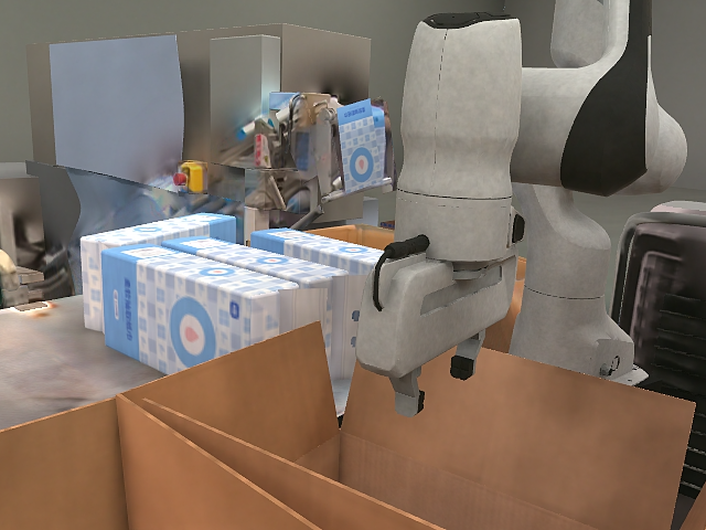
How far does the camera sit from the point at (682, 283) in metres? Return JSON.
Answer:
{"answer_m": 1.29}
In this image, is the point at (194, 86) over 4.9 m away from the camera? Return JSON.
Answer:
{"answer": false}
Give the depth of the point at (206, 133) relative to the camera. Give it in metres. Return JSON.
Answer:
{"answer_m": 2.09}
Of the point at (14, 459) and the point at (316, 169), which sits deeper in the scene? Return JSON.
Answer:
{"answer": "point at (316, 169)"}
Which one is deeper in the image, the point at (118, 362) or the point at (145, 44)? Return JSON.
Answer:
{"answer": "point at (145, 44)"}
how far between the point at (682, 283) and the point at (206, 133)
Give it in metres. Return JSON.
Answer:
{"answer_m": 1.47}
Now find how far the point at (316, 169) is from the point at (194, 86). Give it in metres. Return JSON.
Answer:
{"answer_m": 0.66}
